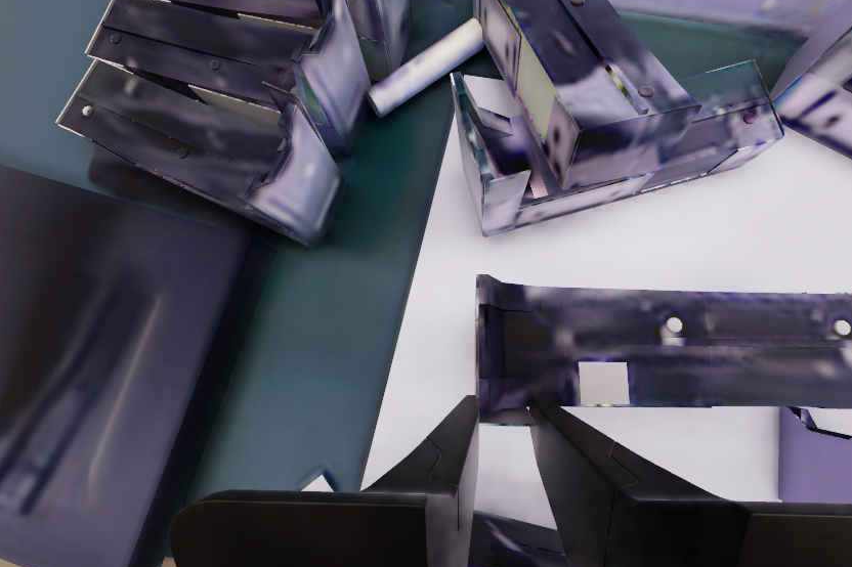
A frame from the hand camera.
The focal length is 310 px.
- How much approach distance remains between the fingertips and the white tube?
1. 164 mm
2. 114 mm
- 2
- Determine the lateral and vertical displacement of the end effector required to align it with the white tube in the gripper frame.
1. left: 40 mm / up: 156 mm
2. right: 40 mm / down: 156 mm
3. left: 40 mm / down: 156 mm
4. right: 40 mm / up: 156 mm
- 1
